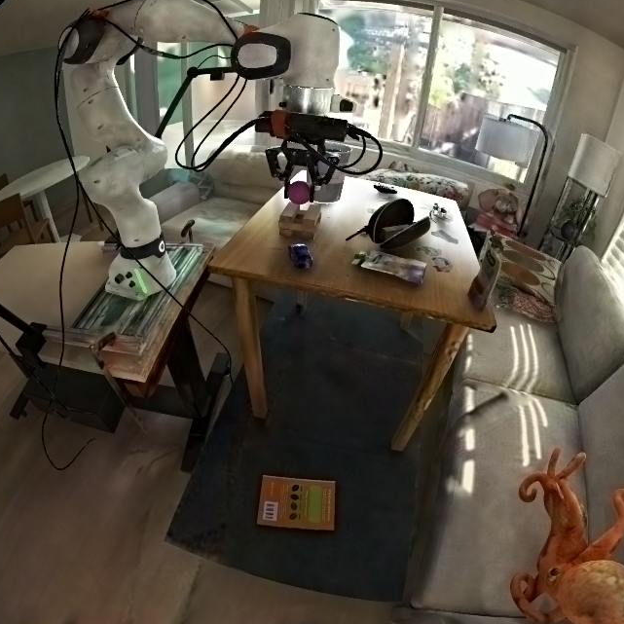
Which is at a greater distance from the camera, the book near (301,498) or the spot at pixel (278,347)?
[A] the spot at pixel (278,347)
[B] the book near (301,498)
A
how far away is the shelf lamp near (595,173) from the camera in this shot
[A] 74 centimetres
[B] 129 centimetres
B
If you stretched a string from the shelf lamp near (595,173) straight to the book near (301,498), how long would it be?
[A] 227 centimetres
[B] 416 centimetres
A
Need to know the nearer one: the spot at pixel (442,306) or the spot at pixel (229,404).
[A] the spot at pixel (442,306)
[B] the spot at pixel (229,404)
A
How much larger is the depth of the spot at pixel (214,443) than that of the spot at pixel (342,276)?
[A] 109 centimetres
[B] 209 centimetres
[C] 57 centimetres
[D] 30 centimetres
D
